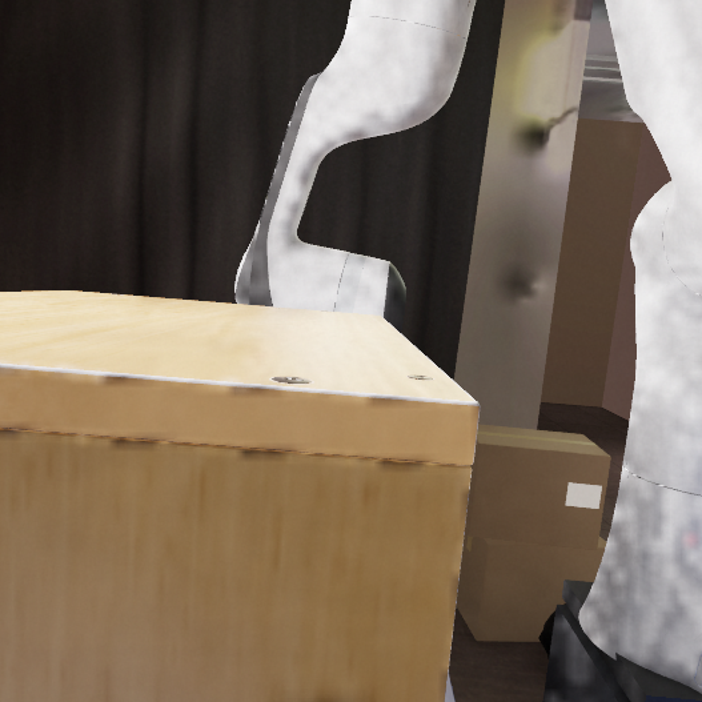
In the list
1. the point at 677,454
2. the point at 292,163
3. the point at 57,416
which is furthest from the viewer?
the point at 292,163

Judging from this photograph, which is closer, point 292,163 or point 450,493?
point 450,493

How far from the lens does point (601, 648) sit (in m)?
0.485

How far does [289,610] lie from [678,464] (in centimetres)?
42.5

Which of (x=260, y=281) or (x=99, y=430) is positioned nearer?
(x=99, y=430)

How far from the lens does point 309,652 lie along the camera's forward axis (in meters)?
0.112

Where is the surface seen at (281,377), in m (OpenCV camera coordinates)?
(-0.013, 0.005, 0.115)

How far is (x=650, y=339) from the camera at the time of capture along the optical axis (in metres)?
0.497

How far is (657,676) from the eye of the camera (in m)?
0.447

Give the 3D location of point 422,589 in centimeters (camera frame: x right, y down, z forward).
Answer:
(1.3, 4.3, 11.1)

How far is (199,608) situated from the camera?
0.364ft

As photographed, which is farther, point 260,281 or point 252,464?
point 260,281

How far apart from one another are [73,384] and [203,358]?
32mm

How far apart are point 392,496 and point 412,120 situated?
20.98 inches

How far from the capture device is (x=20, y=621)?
111 mm

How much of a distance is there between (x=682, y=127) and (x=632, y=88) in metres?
0.063

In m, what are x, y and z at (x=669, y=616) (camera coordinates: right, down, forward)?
(0.233, 0.195, 0.451)

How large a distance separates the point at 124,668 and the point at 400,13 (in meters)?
0.546

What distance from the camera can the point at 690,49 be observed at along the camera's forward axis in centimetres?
42.3

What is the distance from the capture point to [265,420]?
0.352ft

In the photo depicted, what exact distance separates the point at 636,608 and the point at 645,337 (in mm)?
209

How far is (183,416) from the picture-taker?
10.7 centimetres

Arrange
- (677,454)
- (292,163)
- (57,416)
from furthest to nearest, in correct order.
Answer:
(292,163)
(677,454)
(57,416)
